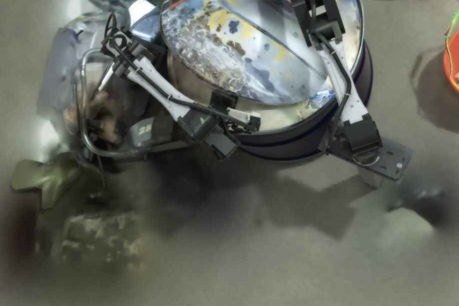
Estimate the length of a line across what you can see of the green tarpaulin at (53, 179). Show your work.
Real size ≈ 20.4 cm
Endpoints: (30, 160), (66, 190)
Size in the image = √((66 − 30)² + (190 − 160)²) = 47 px
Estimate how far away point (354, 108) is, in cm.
112.0
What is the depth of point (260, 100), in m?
1.344
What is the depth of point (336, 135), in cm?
126.7
